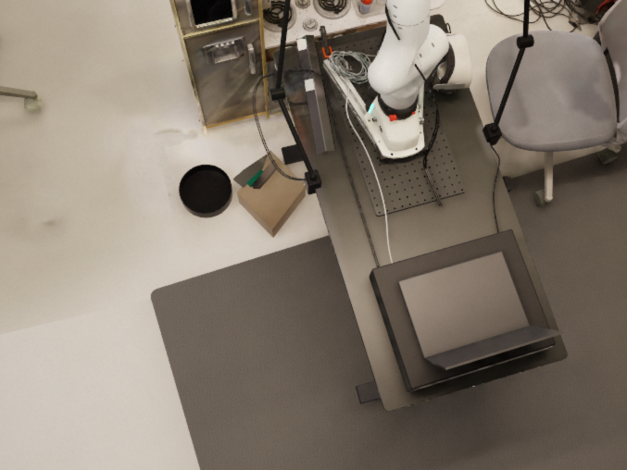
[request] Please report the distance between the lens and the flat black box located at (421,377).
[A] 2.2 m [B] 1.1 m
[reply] A
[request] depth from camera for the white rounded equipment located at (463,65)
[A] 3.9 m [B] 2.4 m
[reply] B
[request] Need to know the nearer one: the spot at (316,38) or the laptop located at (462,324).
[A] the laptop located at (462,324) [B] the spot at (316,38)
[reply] A
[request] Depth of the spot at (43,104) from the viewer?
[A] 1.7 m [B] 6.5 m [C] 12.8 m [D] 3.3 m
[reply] D
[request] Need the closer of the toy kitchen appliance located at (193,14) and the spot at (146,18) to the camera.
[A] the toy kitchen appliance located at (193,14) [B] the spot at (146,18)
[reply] A
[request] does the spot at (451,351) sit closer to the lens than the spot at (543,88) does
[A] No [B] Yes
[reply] B
